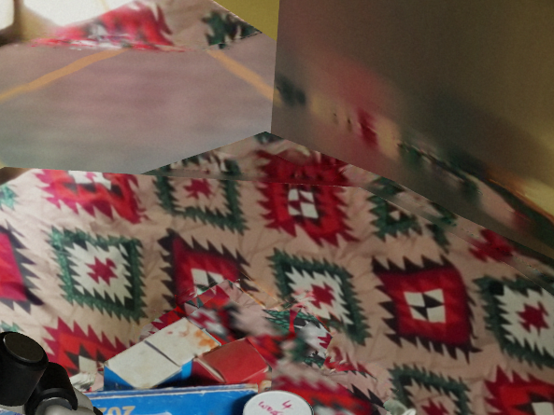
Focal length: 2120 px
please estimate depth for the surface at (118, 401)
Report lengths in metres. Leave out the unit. 2.56
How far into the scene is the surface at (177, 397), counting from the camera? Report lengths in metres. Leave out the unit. 2.57
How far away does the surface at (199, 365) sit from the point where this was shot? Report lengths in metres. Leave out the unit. 2.63
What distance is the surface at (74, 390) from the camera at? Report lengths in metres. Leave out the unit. 2.34
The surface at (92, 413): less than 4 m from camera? yes
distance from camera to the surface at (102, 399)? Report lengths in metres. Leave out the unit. 2.55
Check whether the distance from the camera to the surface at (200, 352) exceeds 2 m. yes
